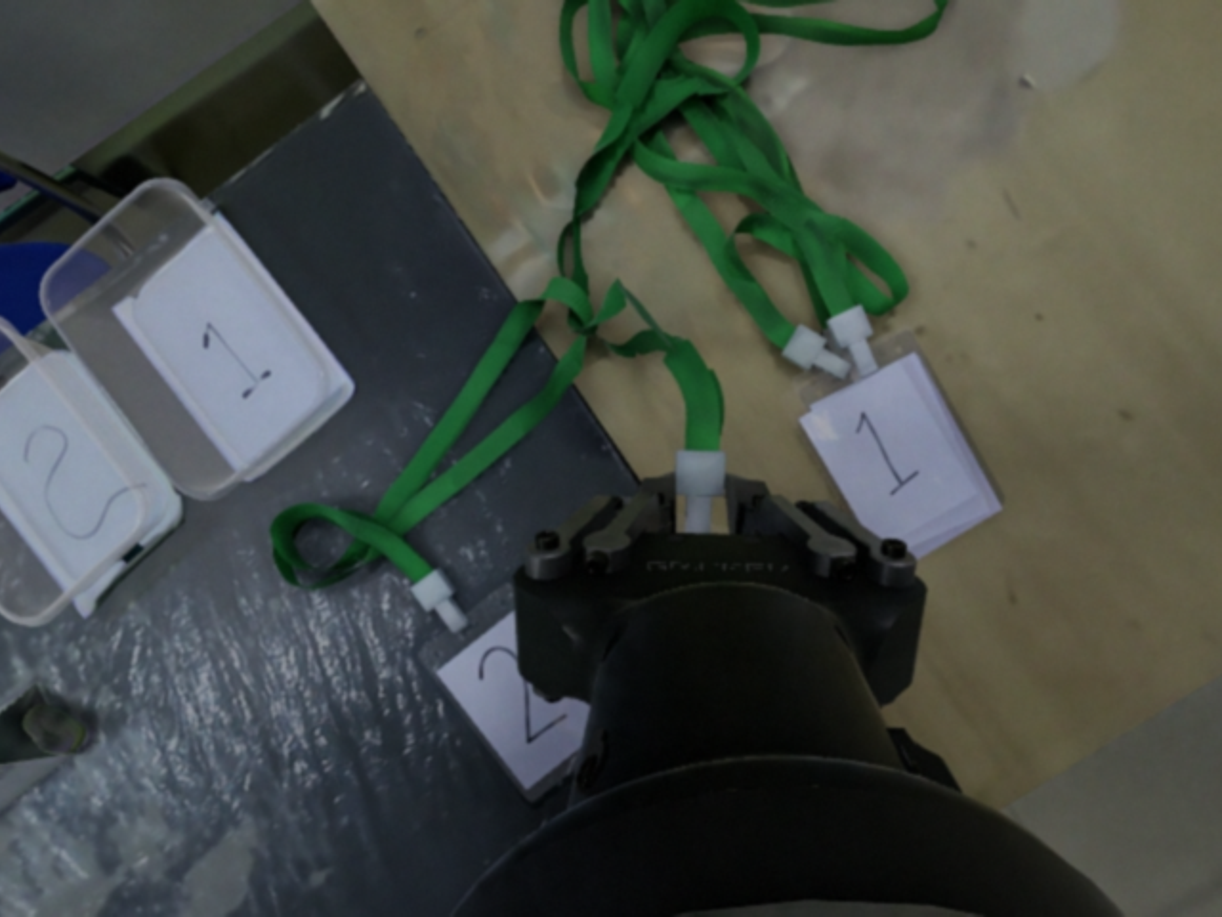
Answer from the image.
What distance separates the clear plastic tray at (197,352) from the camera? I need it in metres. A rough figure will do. 0.35 metres
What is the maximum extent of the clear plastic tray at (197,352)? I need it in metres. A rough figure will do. 0.17 metres
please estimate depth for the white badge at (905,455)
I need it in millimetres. 318 millimetres
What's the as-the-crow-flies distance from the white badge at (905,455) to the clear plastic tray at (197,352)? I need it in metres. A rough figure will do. 0.45 metres
